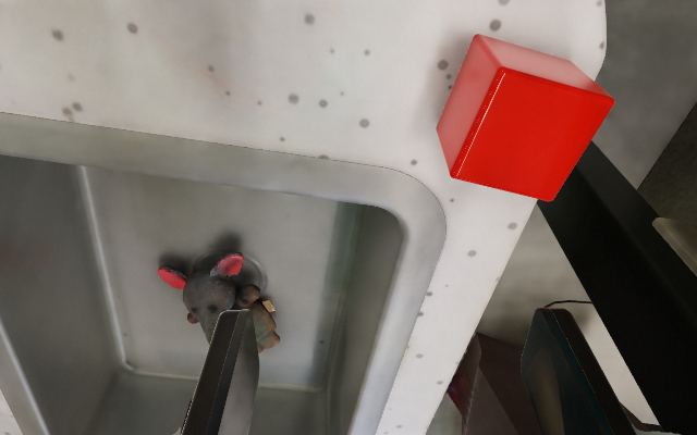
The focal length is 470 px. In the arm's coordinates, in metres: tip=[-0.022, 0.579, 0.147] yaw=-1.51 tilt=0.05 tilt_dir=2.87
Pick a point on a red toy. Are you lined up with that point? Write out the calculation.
Red toy: pixel (532, 117)
Where the gripper would land: (380, 191)
Gap right in the picture ≈ 0.032 m
Gap up in the picture ≈ 0.038 m
Picture right, in the arm's axes = (cos(yaw), sin(yaw)) = (cos(-1.51), sin(-1.51)) = (0.061, -0.998)
Picture up, in the arm's axes = (-sin(yaw), cos(yaw)) = (0.998, 0.061)
Move = gap right × picture right + gap up × picture up = 0.032 × (0.061, -0.998) + 0.038 × (0.998, 0.061) = (0.040, -0.030) m
New position = tip + move = (-0.022, 0.579) + (0.040, -0.030) = (0.018, 0.549) m
Length of the move = √(0.040² + (-0.030)²) = 0.050 m
Lined up (within 0.02 m)? 0.050 ≥ 0.02, so no
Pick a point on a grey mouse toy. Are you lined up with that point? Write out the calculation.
Grey mouse toy: pixel (198, 290)
Where the gripper would land: (380, 191)
Gap right in the picture ≈ -0.093 m
Gap up in the picture ≈ -0.099 m
Picture right, in the arm's axes = (cos(yaw), sin(yaw)) = (cos(-1.51), sin(-1.51)) = (0.061, -0.998)
Picture up, in the arm's axes = (-sin(yaw), cos(yaw)) = (0.998, 0.061)
Move = gap right × picture right + gap up × picture up = -0.093 × (0.061, -0.998) + (-0.099) × (0.998, 0.061) = (-0.104, 0.087) m
New position = tip + move = (-0.022, 0.579) + (-0.104, 0.087) = (-0.126, 0.666) m
Length of the move = √((-0.104)² + 0.087²) = 0.136 m
Lined up (within 0.02 m)? 0.136 ≥ 0.02, so no
